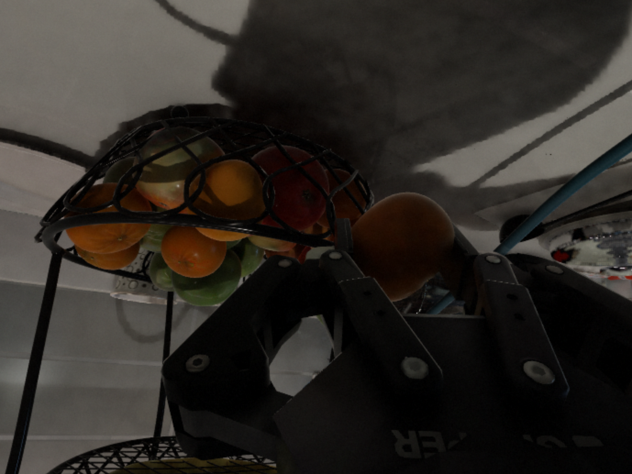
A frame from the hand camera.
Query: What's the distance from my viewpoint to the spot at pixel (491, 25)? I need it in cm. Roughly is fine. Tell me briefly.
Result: The distance between the lens and the spot at pixel (491, 25) is 17 cm.
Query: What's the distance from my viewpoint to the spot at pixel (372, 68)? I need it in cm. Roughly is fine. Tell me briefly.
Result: The distance between the lens and the spot at pixel (372, 68) is 20 cm.
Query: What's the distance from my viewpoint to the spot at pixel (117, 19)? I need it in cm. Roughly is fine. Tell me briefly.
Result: The distance between the lens and the spot at pixel (117, 19) is 19 cm.
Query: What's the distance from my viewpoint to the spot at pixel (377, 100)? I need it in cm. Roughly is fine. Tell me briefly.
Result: The distance between the lens and the spot at pixel (377, 100) is 23 cm.
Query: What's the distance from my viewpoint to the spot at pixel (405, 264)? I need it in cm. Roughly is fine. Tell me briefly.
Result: The distance between the lens and the spot at pixel (405, 264) is 13 cm.
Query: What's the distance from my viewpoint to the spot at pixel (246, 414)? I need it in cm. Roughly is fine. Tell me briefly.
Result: The distance between the lens and the spot at pixel (246, 414) is 7 cm.
